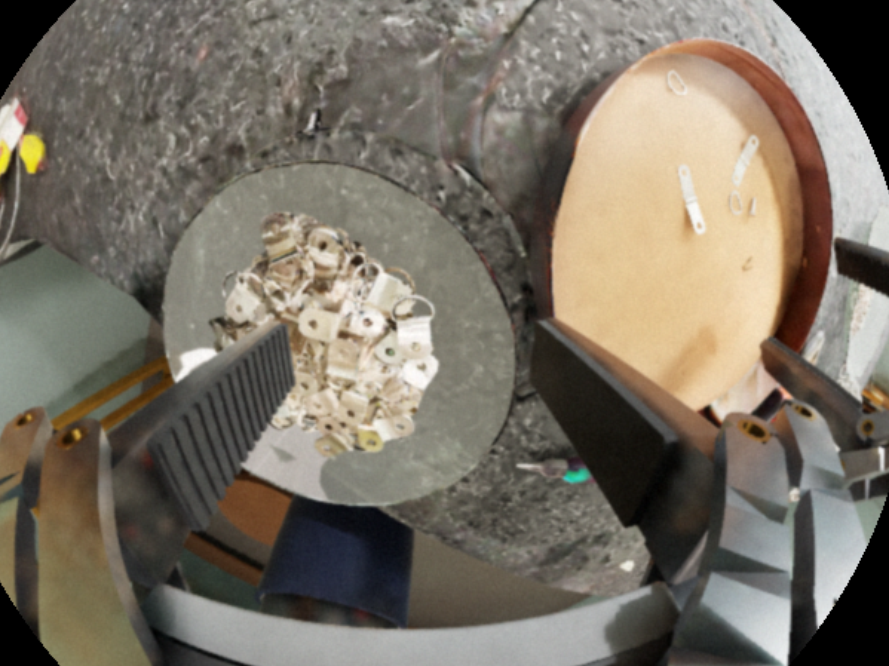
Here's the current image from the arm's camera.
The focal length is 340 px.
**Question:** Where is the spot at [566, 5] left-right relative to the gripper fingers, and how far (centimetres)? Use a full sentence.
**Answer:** Relative to the jaws, the side-to-side position of the spot at [566, 5] is 7.1 centimetres right.

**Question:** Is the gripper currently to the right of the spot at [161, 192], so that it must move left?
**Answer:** Yep.

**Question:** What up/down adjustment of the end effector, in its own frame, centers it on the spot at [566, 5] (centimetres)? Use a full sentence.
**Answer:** The TCP, moving up or down in the gripper's own frame to center on the spot at [566, 5], needs to go 15.4 centimetres up.

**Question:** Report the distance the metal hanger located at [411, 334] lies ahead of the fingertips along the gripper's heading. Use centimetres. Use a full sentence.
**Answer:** The forward offset of the metal hanger located at [411, 334] from the gripper's fingertips along the gripper's pointing direction is 3.1 centimetres.

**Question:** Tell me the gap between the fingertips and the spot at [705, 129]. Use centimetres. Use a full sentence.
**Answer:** Measured from the fingertips, the spot at [705, 129] is 18.4 centimetres away.

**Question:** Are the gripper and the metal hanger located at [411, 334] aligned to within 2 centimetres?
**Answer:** Yep.

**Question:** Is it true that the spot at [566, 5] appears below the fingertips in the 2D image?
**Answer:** Nope.

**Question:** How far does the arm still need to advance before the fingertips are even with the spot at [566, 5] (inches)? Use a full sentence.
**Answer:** The remaining forward travel before the fingers are even with the spot at [566, 5] is 1.1 inches.

